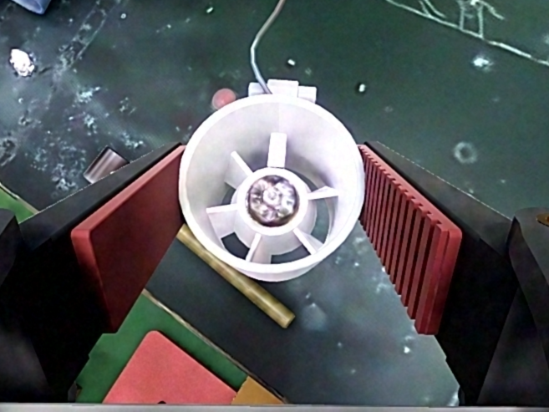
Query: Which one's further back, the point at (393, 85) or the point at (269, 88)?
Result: the point at (393, 85)
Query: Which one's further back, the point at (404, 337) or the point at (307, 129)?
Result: the point at (404, 337)
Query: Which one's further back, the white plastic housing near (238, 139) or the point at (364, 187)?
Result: the white plastic housing near (238, 139)
